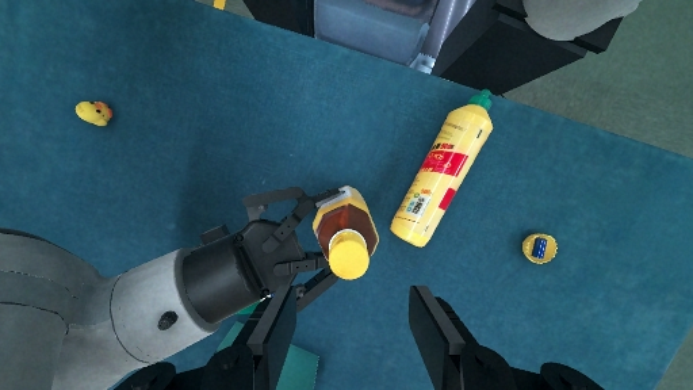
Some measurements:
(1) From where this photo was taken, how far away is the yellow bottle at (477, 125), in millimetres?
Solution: 286
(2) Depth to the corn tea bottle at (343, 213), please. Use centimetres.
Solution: 19.4
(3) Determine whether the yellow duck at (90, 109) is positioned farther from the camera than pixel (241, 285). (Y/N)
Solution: Y
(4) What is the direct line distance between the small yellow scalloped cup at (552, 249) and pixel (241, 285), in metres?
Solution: 0.442
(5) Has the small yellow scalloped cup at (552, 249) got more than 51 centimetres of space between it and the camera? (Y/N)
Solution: N
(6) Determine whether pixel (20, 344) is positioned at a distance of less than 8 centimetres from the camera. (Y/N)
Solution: N
